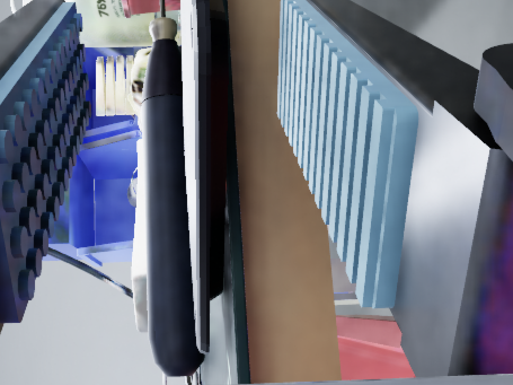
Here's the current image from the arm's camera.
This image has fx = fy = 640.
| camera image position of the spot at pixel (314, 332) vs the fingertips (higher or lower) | lower |
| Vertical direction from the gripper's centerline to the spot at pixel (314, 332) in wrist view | down |
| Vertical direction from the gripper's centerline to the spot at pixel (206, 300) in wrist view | down |
